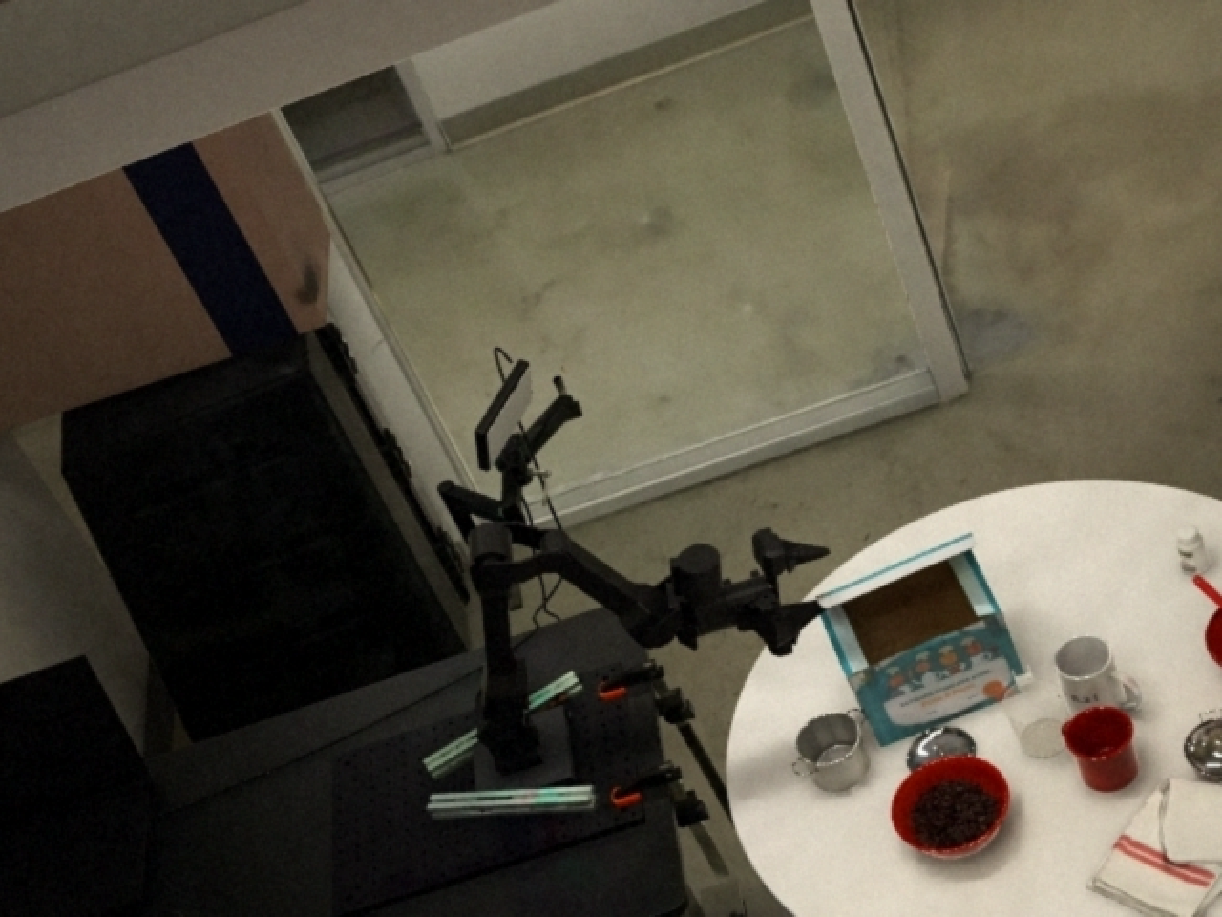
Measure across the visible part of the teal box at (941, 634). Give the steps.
Real size ≈ 22.9 cm
Opposite edges: (846, 674), (1000, 610)
Size in the image = √((1000 − 846)² + (674 − 610)²) = 167 px
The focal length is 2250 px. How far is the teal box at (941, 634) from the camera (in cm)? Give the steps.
Distance from the camera = focal length × real size / size in the image = 2250 × 22.9 / 167 = 308.5 cm
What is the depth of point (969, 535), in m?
3.060
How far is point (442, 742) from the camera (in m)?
3.278
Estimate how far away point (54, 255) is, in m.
3.954
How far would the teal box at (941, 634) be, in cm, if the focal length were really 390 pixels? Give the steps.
Distance from the camera = focal length × real size / size in the image = 390 × 22.9 / 167 = 53.5 cm
